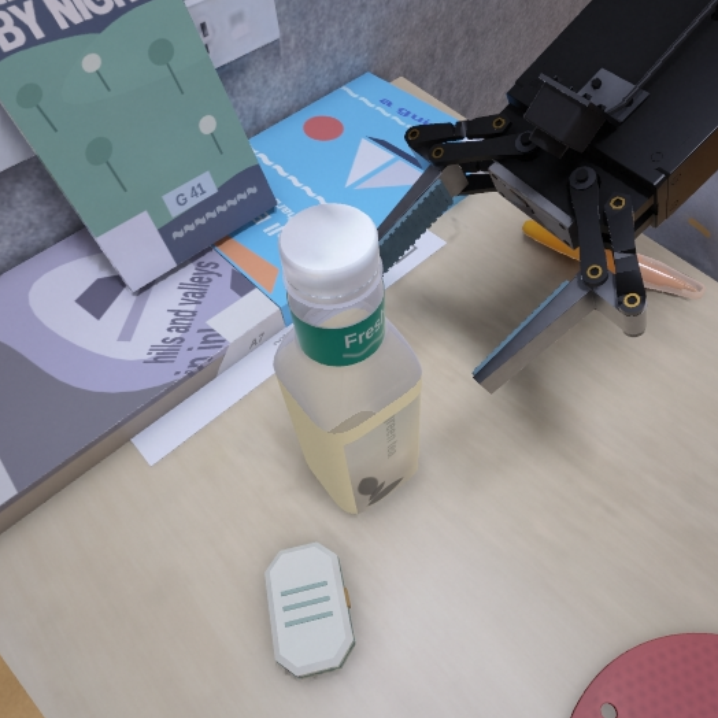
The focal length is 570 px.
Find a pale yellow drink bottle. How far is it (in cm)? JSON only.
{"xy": [365, 392], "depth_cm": 25.2}
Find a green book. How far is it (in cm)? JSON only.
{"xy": [145, 136], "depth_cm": 40.5}
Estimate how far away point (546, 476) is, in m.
0.37
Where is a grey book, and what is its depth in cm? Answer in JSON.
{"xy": [56, 362], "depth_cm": 41.0}
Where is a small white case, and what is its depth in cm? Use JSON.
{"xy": [324, 614], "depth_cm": 30.6}
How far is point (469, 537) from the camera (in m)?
0.35
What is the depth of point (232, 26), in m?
0.46
